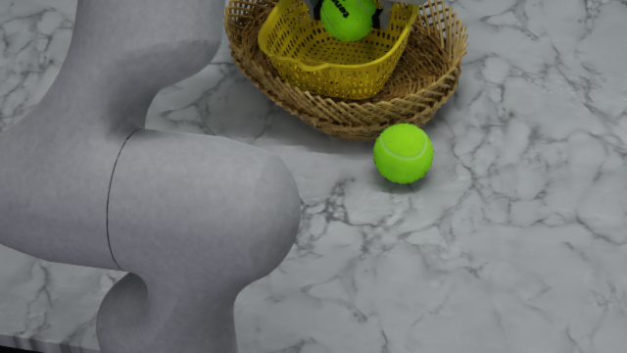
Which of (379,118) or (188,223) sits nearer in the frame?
(188,223)

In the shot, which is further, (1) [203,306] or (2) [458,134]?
(2) [458,134]

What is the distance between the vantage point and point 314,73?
2060 mm

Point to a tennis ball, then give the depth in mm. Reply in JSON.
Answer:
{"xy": [397, 159], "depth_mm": 1883}

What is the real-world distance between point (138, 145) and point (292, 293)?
0.48 meters

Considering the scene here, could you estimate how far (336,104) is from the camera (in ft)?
6.33

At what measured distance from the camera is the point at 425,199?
6.226 ft

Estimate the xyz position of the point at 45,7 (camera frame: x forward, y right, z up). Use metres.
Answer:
(2.256, -0.329, 0.208)

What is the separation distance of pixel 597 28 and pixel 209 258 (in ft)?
2.88

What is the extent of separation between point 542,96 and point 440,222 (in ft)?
0.75

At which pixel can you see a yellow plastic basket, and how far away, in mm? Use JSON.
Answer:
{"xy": [371, 77], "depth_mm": 1972}

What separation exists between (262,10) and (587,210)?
0.49 metres

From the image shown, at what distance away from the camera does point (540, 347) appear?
171.6 centimetres

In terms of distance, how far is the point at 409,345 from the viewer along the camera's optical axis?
5.700ft

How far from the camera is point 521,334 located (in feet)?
5.68

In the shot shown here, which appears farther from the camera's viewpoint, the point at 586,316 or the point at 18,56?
the point at 18,56

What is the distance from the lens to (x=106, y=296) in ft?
4.86

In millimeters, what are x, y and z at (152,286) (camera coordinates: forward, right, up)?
(1390, -122, -83)

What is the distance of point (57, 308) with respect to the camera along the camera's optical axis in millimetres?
1833
